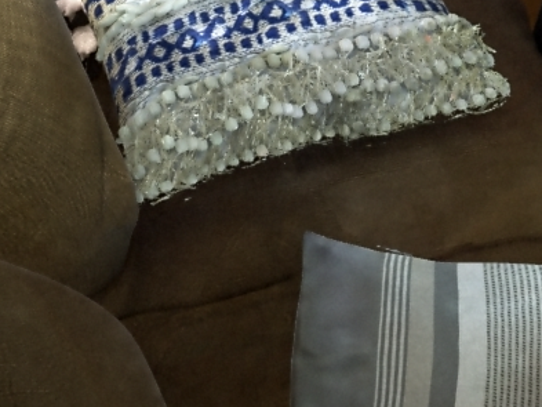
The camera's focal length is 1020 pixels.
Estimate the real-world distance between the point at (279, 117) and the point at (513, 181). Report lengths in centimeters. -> Approximately 29.8cm.
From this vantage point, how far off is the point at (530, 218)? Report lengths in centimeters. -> Approximately 120.2cm.
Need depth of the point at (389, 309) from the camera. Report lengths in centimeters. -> Approximately 99.7cm.
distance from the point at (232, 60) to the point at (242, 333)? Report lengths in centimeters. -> Approximately 31.2cm.
